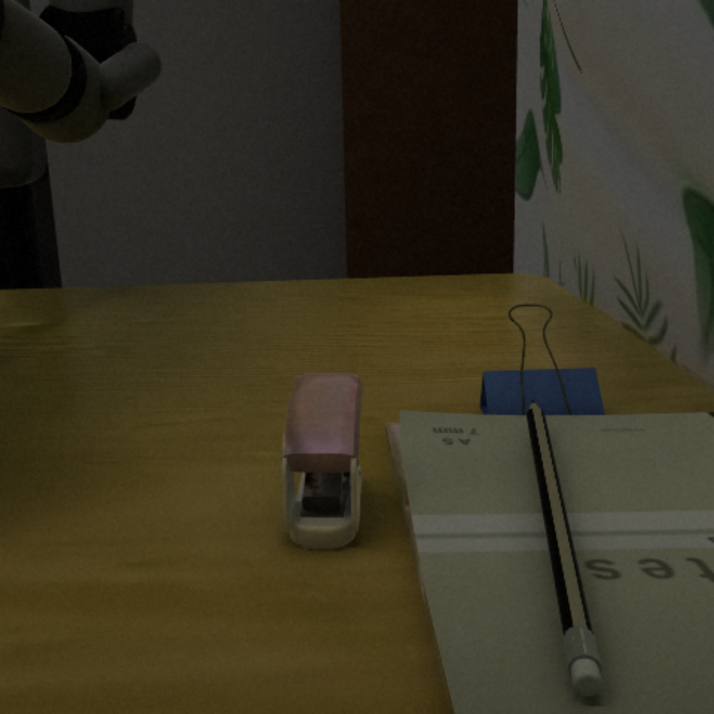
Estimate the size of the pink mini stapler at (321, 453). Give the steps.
Physical size ≈ 6.5 cm
Opposite edges: (320, 548), (322, 373)
Apparent size = √((322 − 320)² + (548 − 373)²) = 175 px
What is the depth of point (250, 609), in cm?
26.6
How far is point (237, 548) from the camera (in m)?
0.304
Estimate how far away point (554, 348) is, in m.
0.531
